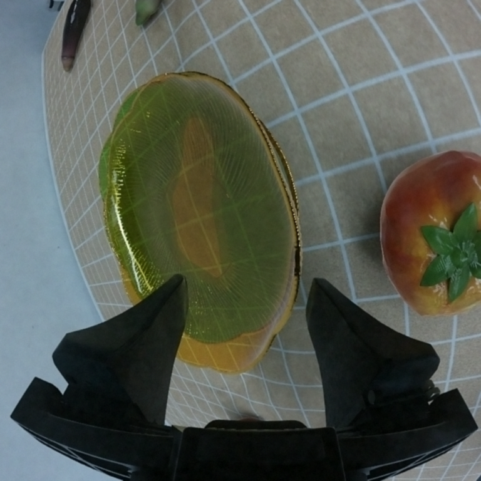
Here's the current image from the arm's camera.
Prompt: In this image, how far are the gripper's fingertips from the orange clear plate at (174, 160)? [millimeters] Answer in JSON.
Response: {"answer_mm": 149}

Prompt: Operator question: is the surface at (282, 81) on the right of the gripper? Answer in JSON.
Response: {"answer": true}

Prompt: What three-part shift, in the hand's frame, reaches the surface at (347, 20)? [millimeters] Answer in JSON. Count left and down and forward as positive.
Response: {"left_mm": -64, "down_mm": -165, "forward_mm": 56}

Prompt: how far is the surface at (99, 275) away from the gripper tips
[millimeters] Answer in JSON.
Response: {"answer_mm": 441}

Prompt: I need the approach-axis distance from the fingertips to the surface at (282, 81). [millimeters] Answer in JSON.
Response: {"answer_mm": 80}

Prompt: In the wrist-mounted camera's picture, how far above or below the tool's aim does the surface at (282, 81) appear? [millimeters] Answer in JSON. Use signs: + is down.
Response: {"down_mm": -117}

